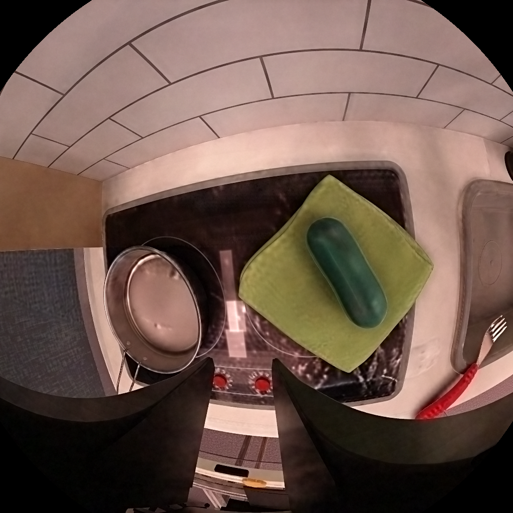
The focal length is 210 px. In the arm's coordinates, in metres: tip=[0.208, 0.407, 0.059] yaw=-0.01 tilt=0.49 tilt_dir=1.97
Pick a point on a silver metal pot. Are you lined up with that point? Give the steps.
Silver metal pot: pixel (143, 310)
Spot straight below the gripper: (258, 333)
Error right in the image ~ -0.105 m
Error up in the image ~ 0.006 m
Image right, in the arm's axes = (cos(yaw), sin(yaw)) = (cos(-0.01), sin(-0.01)) = (1.000, -0.010)
Image up, in the arm's axes = (-sin(yaw), cos(yaw)) = (0.010, 1.000)
Move = error right * image right + error up * image up = -0.105 * (1.000, -0.010) + 0.006 * (0.010, 1.000) = (-0.105, 0.007) m
New position = tip + move = (0.208, 0.407) + (-0.105, 0.007) = (0.103, 0.414) m
Length of the move = sqrt((-0.105)**2 + 0.007**2) = 0.105 m
Lined up (within 0.02 m)? 0.105 >= 0.02, so no
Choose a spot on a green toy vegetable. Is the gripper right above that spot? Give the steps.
Green toy vegetable: pixel (330, 244)
Spot straight below the gripper: (258, 333)
Error right in the image ~ 0.044 m
Error up in the image ~ 0.064 m
Image right, in the arm's axes = (cos(yaw), sin(yaw)) = (cos(-0.01), sin(-0.01)) = (1.000, -0.010)
Image up, in the arm's axes = (-sin(yaw), cos(yaw)) = (0.010, 1.000)
Move = error right * image right + error up * image up = 0.044 * (1.000, -0.010) + 0.064 * (0.010, 1.000) = (0.045, 0.064) m
New position = tip + move = (0.208, 0.407) + (0.045, 0.064) = (0.253, 0.471) m
Length of the move = sqrt(0.045**2 + 0.064**2) = 0.078 m
Lined up (within 0.02 m)? 0.078 >= 0.02, so no
